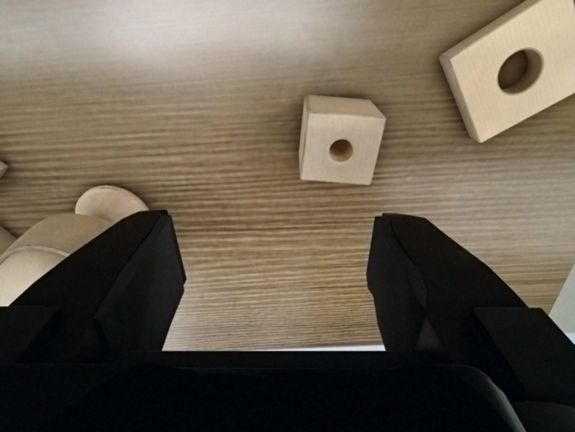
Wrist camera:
The estimated distance from the flat wooden square at (546, 45) to the wooden block at (341, 141) is 3.4 inches.
The camera sees the spot at (514, 50) at a depth of 5.2 inches.
The actual distance between the spot at (175, 243) and the spot at (514, 50) is close to 5.8 inches.
The camera sees the spot at (61, 167) at a depth of 6.7 inches.
The distance between the camera and the spot at (567, 196) comes out to 7.0 inches.
As the crow flies, the spot at (507, 40) to the spot at (61, 167) is 8.4 inches.
In the real scene, the spot at (412, 66) and the spot at (276, 9) are separated by 2.5 inches, point to point.
Out of the spot at (507, 40) and the spot at (175, 243), the one further from the camera is the spot at (507, 40).
